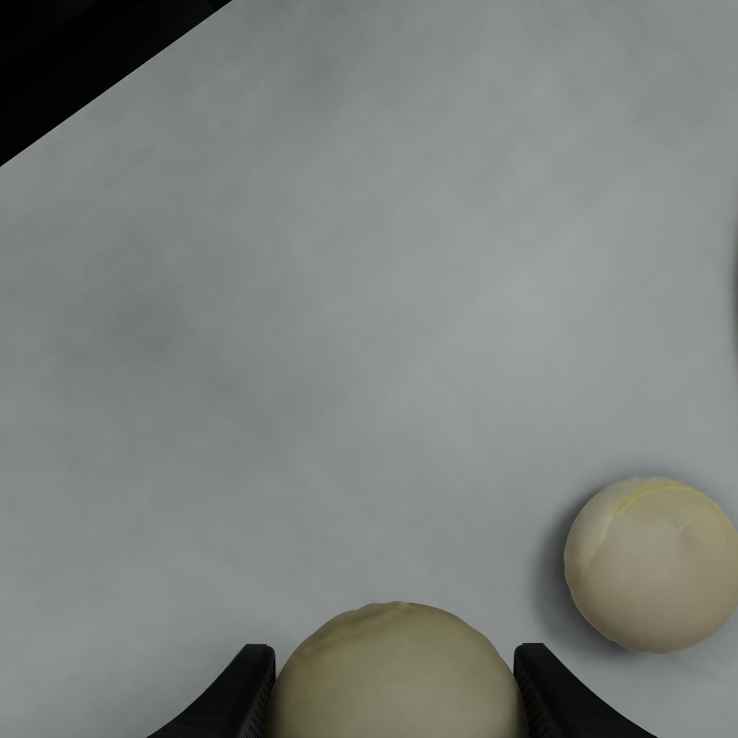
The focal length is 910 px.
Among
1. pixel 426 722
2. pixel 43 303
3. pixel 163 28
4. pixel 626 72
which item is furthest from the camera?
pixel 163 28

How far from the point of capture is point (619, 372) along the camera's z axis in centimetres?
29.3

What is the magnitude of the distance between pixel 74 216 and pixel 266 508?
0.343 ft

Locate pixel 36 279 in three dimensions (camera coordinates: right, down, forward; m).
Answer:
(-0.098, -0.026, 0.269)

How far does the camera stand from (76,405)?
272 millimetres

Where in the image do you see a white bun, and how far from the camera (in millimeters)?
(653, 543), 255 millimeters

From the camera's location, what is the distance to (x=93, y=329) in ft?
0.891

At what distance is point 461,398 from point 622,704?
113mm

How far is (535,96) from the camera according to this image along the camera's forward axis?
0.943ft

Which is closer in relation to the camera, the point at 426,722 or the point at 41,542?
the point at 426,722

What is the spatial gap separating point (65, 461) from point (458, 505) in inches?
4.74

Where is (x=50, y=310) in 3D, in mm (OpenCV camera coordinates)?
(-94, -17, 270)

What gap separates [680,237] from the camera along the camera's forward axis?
29.5 centimetres

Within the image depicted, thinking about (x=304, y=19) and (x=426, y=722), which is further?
(x=304, y=19)

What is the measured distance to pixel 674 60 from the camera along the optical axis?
0.962 ft

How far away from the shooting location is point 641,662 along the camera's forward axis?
296mm

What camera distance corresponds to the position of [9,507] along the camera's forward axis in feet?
0.885

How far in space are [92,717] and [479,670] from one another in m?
0.160
